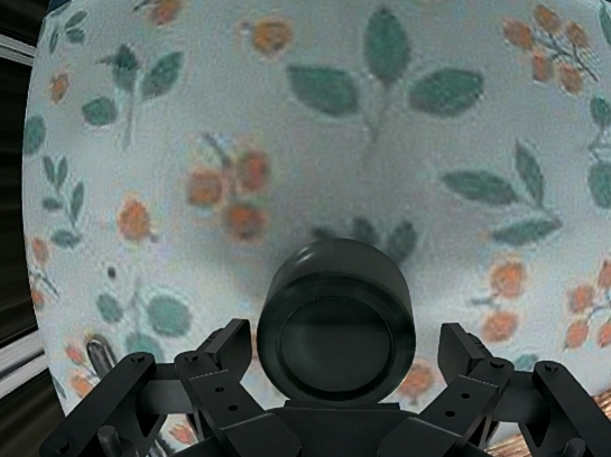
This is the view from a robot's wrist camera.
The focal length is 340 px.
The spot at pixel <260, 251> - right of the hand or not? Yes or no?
no
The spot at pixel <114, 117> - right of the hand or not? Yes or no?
no
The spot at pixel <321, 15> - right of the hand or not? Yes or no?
no
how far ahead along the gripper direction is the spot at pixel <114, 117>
27 mm
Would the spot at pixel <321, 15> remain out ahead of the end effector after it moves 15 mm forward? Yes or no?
yes
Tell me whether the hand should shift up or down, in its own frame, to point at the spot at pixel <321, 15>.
up
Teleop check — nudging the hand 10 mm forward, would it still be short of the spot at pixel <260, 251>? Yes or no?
yes
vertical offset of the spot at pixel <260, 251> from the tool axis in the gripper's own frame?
up: 35 mm
